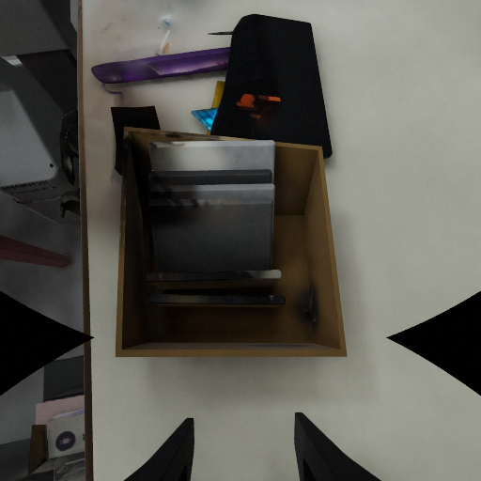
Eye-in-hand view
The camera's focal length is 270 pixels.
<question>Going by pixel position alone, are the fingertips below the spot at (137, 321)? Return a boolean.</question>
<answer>True</answer>
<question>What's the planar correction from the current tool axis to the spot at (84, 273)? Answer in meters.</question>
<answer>left 0.111 and up 0.043</answer>
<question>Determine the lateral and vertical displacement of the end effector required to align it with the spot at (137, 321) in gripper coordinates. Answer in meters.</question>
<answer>left 0.060 and up 0.026</answer>
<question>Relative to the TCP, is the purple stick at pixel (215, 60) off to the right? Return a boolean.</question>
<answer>False</answer>
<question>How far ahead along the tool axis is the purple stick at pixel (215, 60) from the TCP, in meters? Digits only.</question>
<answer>0.150</answer>
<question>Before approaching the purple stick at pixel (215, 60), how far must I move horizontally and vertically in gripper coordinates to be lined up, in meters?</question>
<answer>left 0.023 and up 0.215</answer>
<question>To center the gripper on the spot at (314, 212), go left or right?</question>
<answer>right</answer>
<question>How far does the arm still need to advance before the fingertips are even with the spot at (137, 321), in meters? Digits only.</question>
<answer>0.046</answer>
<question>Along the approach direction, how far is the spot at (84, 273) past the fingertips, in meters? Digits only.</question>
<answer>0.084</answer>
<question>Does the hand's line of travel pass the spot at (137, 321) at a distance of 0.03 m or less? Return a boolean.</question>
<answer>False</answer>
